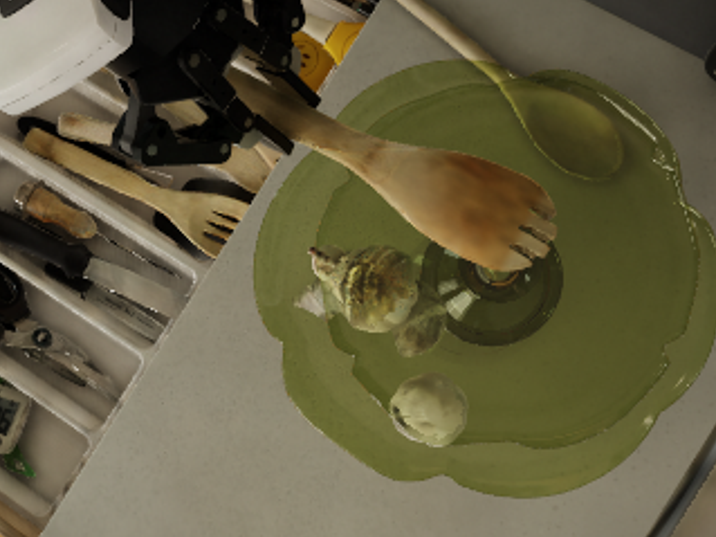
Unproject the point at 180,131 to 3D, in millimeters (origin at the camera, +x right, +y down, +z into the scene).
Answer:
(-92, -71, 538)

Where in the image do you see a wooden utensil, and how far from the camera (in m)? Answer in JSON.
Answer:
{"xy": [483, 205], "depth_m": 0.554}

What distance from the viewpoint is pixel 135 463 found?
0.852 meters

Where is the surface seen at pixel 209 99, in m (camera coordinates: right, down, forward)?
(-0.074, -0.084, 0.521)

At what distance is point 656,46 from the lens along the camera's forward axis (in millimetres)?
872

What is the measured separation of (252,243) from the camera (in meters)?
0.872

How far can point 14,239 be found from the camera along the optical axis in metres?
1.009

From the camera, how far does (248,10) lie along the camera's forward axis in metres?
1.071

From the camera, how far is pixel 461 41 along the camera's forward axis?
874mm

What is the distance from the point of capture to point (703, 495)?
0.295 m

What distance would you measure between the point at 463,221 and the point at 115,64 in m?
0.196

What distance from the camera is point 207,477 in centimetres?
84.6
